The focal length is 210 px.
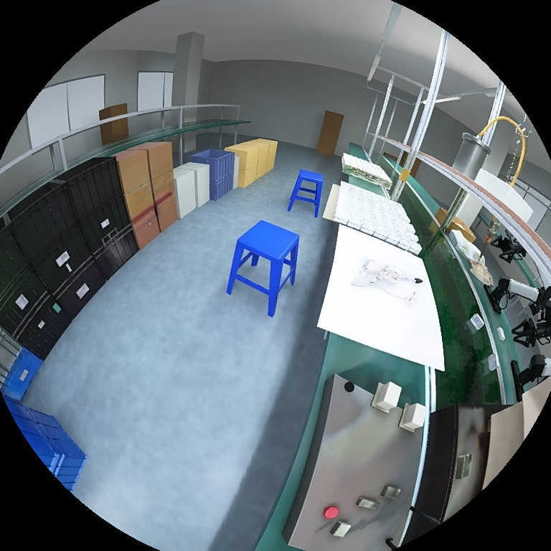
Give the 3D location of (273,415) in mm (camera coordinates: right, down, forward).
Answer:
(-9, 732, 902)

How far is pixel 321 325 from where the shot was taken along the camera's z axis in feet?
1.479

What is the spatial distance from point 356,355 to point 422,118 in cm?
128.0

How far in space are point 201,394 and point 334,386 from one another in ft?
2.960

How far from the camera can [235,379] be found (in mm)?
1012

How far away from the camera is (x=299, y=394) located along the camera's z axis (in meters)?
1.001

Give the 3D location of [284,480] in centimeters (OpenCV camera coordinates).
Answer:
(1.5, 35.3, 22.9)

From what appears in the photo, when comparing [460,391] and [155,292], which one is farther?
[155,292]

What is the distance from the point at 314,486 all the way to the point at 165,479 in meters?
0.976

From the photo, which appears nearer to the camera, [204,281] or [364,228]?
[364,228]

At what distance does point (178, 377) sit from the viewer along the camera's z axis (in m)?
0.952

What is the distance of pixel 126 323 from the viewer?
42.92 inches

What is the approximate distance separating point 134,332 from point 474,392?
1670 mm

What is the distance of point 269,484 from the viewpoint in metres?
0.628

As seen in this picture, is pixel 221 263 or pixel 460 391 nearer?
pixel 460 391

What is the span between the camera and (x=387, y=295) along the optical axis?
55.1cm

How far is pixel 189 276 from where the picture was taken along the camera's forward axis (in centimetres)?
146.1
